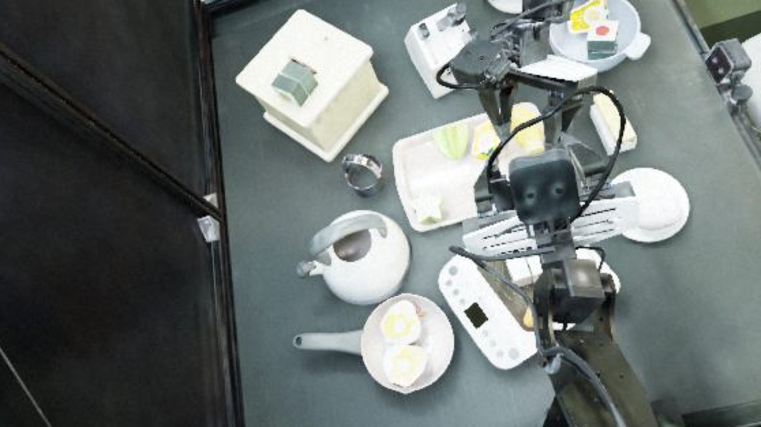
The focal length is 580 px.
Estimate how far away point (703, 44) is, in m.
0.819
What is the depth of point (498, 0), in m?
0.895
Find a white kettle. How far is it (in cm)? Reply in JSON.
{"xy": [360, 238], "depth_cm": 81.8}
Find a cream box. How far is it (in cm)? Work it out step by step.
Position in the image: (348, 70)
Edge pixels: (268, 42), (364, 121)
Apparent span = √((364 - 268)² + (121 - 42)²) = 124 px
Actual span ≈ 18.2 cm
Distance from the camera = focal length × actual span / apparent span = 580 × 18.2 / 124 = 85.1 cm
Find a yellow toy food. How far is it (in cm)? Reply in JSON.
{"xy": [583, 15], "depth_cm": 83.8}
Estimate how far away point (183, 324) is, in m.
0.726
